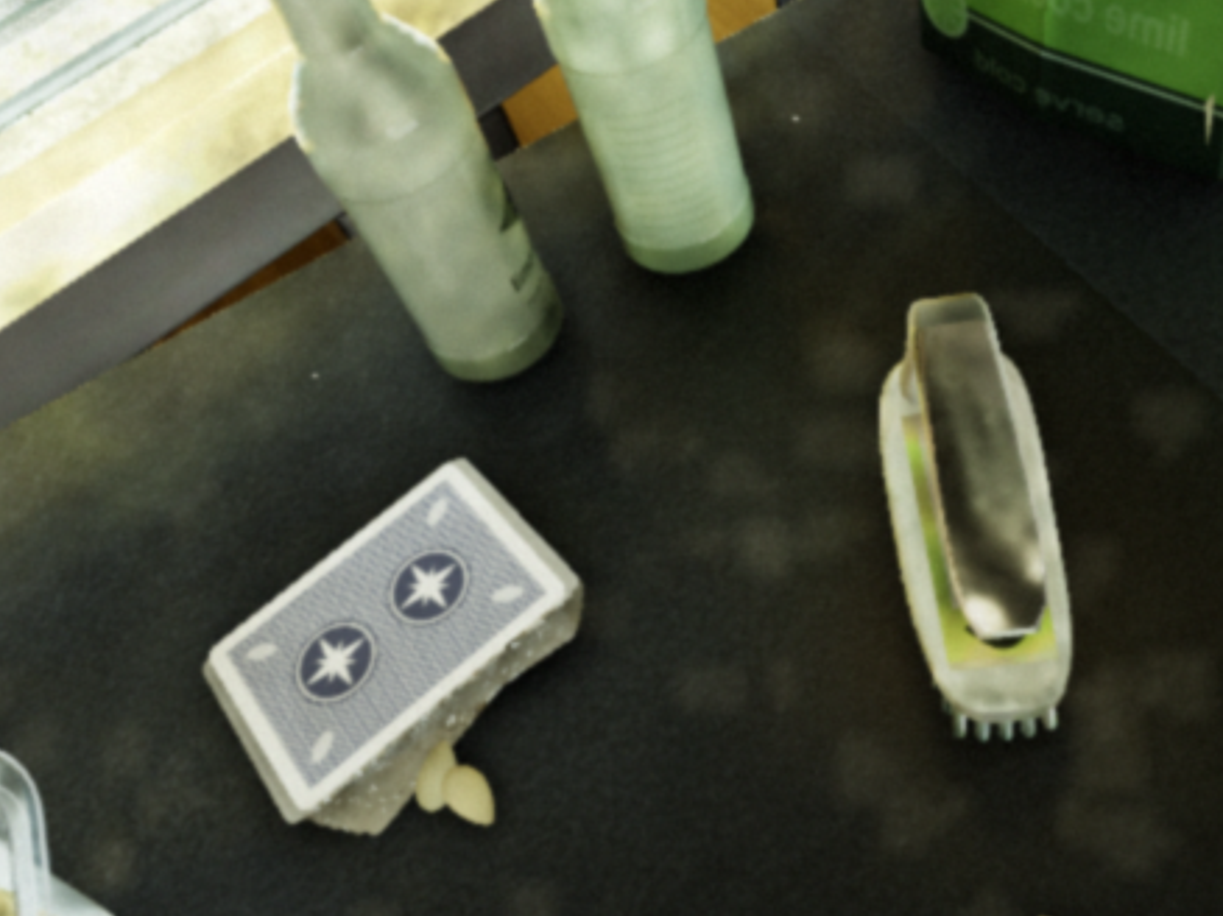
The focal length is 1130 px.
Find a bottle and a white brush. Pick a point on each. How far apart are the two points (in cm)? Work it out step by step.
Bottle: pixel (490, 283), depth ≈ 33.9 cm
White brush: pixel (1001, 529), depth ≈ 23.2 cm
Gap across the image ≈ 14.0 cm
Depth gap = 33.9 - 23.2 = 10.7 cm
Distance = √(gap across the image² + depth gap²) = √(14.0² + 10.7²) = 17.6 cm
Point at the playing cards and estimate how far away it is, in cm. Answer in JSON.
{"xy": [372, 800], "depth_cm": 29.8}
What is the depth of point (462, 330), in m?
0.350
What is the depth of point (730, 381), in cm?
35.0
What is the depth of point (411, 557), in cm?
32.1
